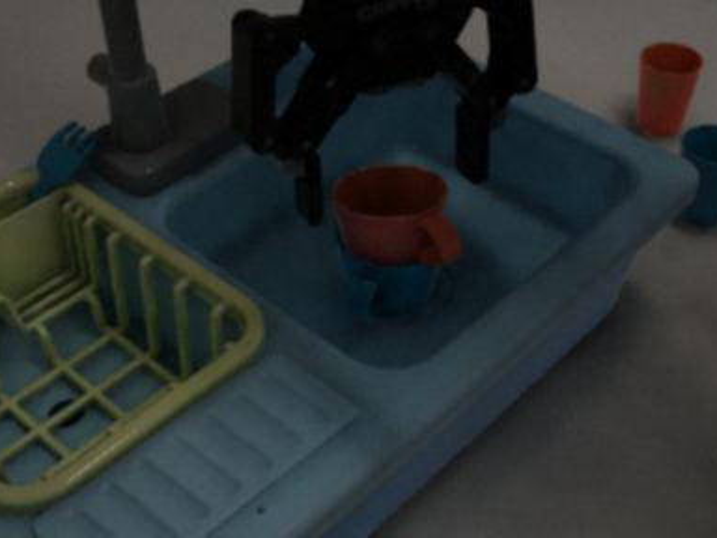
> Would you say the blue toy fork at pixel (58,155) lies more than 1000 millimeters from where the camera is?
no
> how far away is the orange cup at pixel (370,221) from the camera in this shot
539 millimeters
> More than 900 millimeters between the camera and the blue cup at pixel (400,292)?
no
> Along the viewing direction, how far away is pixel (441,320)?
584 millimeters
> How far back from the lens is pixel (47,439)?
517 millimeters
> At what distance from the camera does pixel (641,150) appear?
587 millimeters
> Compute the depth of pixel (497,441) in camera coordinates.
569 millimeters
